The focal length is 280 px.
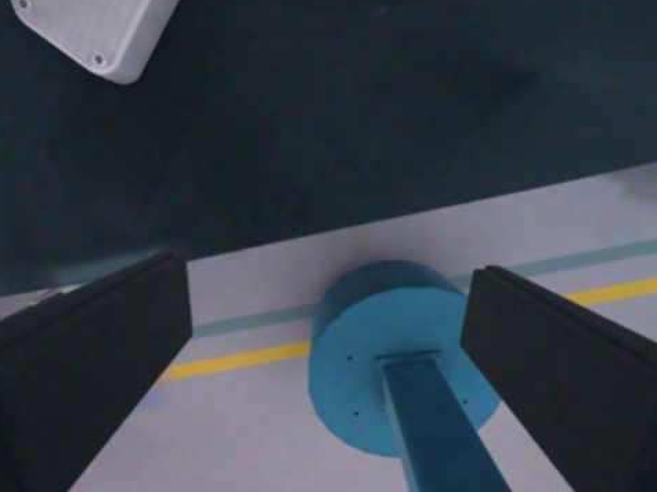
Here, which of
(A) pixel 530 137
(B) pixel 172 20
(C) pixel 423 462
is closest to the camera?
(B) pixel 172 20

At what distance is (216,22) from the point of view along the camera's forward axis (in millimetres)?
166

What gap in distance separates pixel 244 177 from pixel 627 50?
0.250 meters

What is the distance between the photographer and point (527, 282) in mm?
61

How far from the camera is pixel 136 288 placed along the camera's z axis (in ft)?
0.167

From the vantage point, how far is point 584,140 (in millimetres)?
187

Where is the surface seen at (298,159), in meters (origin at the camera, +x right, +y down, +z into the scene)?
(-0.021, -0.057, 0.187)

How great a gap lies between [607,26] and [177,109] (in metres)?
0.266

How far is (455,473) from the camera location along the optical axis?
0.467 m

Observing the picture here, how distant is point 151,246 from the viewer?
0.654ft

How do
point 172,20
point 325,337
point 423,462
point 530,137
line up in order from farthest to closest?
point 325,337 > point 423,462 > point 530,137 > point 172,20

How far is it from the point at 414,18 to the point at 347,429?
0.929 metres

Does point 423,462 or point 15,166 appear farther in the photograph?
point 423,462

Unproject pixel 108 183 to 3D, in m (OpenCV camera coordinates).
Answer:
(-0.149, -0.042, 0.188)

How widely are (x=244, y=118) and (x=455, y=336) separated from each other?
75.4cm

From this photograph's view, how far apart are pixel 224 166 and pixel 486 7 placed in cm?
18.4

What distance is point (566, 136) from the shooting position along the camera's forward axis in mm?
186

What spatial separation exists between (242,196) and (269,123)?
51 millimetres

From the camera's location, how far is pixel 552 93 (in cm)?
18.0

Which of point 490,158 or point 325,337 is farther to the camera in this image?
point 325,337

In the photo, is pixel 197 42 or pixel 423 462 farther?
pixel 423 462

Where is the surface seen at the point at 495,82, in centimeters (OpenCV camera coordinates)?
(10.4, -10.2, 17.7)

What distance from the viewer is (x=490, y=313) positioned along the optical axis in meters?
0.064
